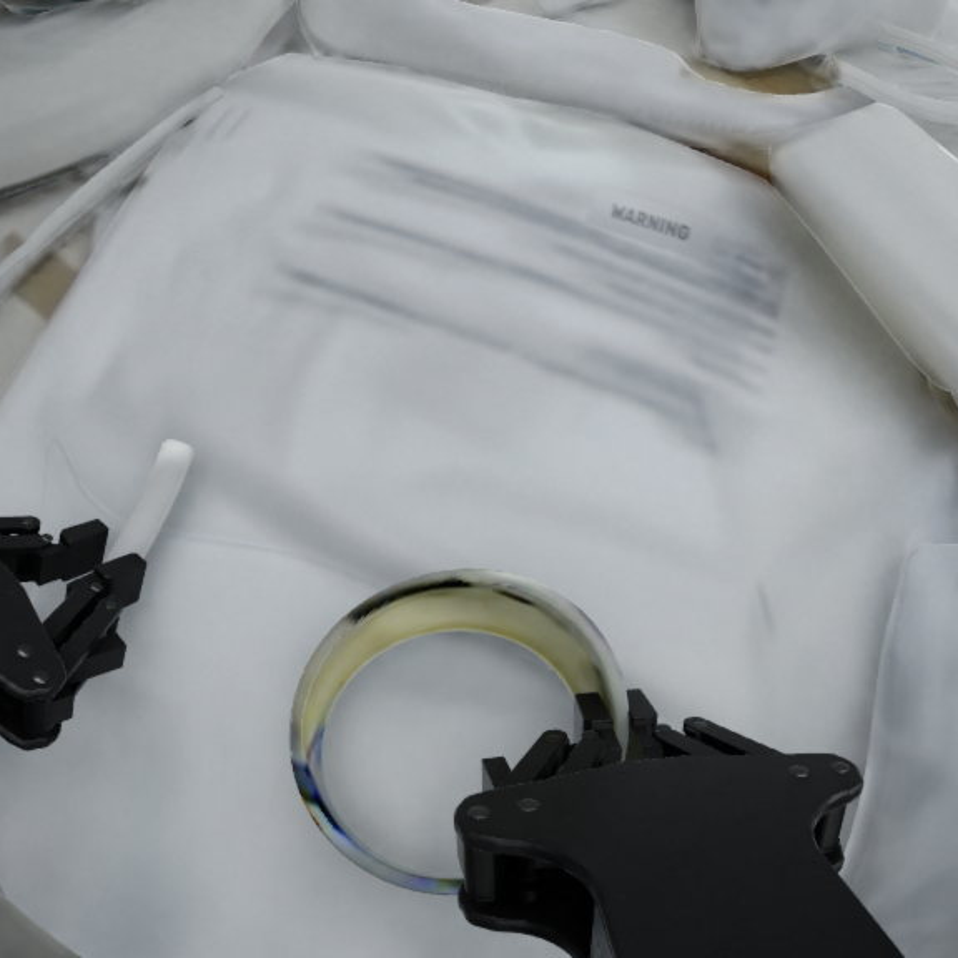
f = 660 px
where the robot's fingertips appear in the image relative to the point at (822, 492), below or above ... below
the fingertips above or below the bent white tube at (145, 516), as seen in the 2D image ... below
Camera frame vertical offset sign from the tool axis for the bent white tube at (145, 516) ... up
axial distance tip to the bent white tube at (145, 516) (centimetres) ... 3.2
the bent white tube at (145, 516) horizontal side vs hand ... left
